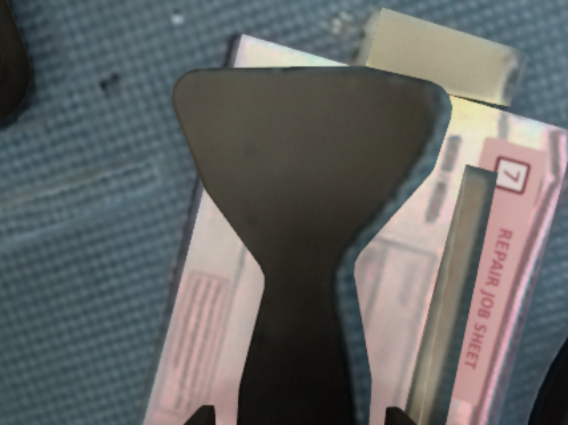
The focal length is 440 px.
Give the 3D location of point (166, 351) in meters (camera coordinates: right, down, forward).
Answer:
(-0.035, 0.042, 0.133)

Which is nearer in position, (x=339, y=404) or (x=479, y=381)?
(x=339, y=404)

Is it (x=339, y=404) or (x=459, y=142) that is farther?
(x=459, y=142)

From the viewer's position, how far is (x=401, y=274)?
128mm

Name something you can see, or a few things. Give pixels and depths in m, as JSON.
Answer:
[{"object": "black plastic scraper", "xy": [333, 141], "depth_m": 0.090}, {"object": "metal tweezers", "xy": [434, 349], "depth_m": 0.126}]

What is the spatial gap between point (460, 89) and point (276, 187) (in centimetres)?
6.5

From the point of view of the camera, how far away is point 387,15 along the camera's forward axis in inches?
4.67

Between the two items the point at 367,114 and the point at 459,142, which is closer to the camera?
the point at 367,114

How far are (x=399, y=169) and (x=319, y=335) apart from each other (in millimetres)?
40

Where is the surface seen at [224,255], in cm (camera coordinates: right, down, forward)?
(-1.7, 1.3, 12.8)

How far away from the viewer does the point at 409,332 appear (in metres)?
0.130

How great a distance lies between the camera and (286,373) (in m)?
0.098

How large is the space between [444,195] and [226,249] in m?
0.064

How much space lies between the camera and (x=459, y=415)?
0.437ft

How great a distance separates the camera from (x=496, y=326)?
12.9cm

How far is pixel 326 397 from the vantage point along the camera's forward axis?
0.323 feet

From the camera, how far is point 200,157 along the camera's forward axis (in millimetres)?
91

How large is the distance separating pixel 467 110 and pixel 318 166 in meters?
0.056
